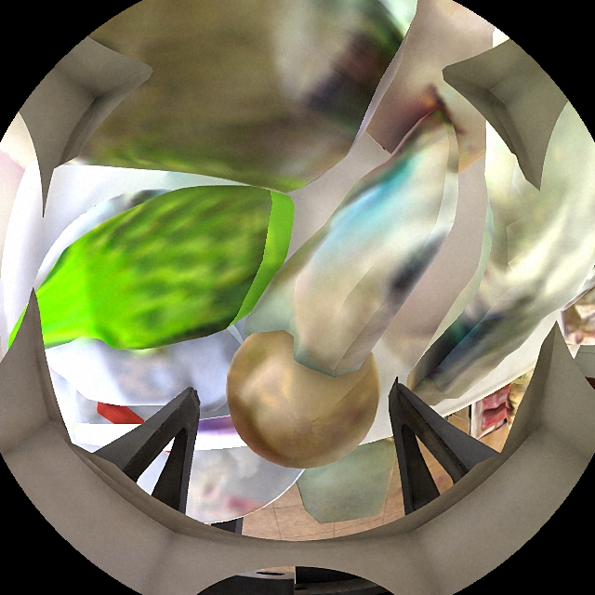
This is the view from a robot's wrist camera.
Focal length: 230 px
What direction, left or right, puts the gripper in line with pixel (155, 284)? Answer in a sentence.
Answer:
Aligning the TCP with pixel (155, 284) requires a shift to the left.
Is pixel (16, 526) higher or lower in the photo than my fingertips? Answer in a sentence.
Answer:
Pixel (16, 526) is lower in the photo.
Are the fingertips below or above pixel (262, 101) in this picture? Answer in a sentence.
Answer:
The fingertips appear below pixel (262, 101) in the picture.
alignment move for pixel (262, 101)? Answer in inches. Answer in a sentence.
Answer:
Lining up the fingers on pixel (262, 101) means moving them 0.4 inches to the left and 4.7 inches up.
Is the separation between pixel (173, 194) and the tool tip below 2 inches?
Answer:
nope
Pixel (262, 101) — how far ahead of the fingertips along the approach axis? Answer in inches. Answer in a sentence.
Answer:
The fingertips would come level with pixel (262, 101) after a forward move of 0.8 inches.
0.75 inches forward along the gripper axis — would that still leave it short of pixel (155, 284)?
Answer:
nope
